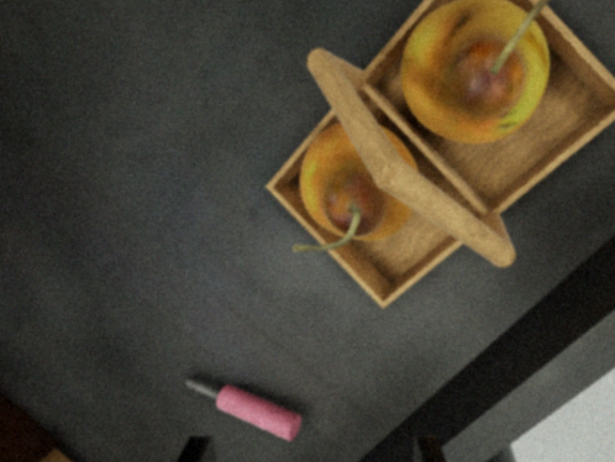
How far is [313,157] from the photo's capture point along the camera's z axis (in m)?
0.24

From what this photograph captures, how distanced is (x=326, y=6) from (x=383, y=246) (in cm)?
16.5

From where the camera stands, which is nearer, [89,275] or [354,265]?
[354,265]

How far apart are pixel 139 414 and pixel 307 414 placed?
0.20 metres

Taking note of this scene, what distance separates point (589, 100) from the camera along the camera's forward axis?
23.7 cm

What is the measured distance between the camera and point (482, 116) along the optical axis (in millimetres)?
194

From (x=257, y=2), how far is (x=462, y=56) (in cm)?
17.2

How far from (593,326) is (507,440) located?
87 mm

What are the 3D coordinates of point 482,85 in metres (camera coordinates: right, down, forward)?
(0.076, -0.062, 0.177)

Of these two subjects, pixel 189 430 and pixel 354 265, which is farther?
pixel 189 430

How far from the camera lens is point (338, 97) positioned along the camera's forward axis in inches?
6.23

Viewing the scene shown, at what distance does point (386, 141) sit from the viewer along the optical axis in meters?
0.14

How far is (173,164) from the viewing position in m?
0.35

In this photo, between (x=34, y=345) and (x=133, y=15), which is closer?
(x=133, y=15)

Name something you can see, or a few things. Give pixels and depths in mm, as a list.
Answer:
- yellow pear [497,73]: 174 mm

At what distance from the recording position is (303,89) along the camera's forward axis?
0.983ft

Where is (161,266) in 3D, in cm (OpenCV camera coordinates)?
(-13.0, 3.4, 38.2)

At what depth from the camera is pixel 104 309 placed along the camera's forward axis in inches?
16.52
